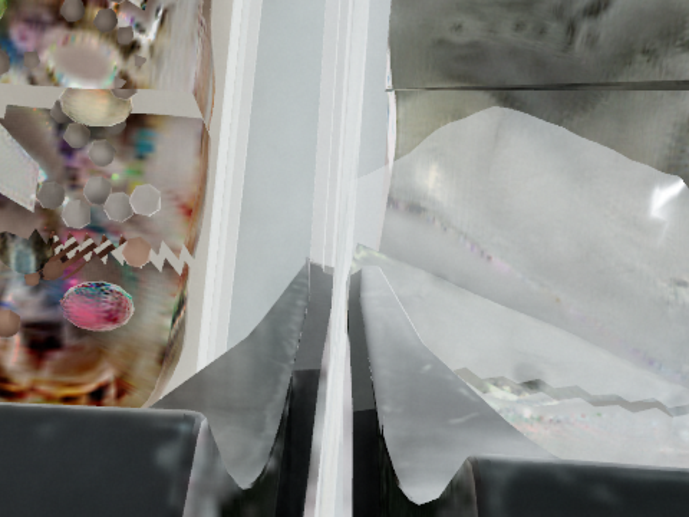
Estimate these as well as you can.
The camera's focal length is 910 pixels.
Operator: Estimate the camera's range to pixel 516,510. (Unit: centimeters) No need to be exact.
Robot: Roughly 3cm from the viewpoint.
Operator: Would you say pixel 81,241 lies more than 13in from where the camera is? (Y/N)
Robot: N
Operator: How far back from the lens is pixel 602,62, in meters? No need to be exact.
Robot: It's about 0.14m away.
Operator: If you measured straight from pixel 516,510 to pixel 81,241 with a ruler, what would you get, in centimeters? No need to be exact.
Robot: It comes to 16cm.
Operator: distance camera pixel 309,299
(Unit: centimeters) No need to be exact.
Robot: 12cm from the camera.
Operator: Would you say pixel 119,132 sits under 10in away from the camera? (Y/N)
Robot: Y
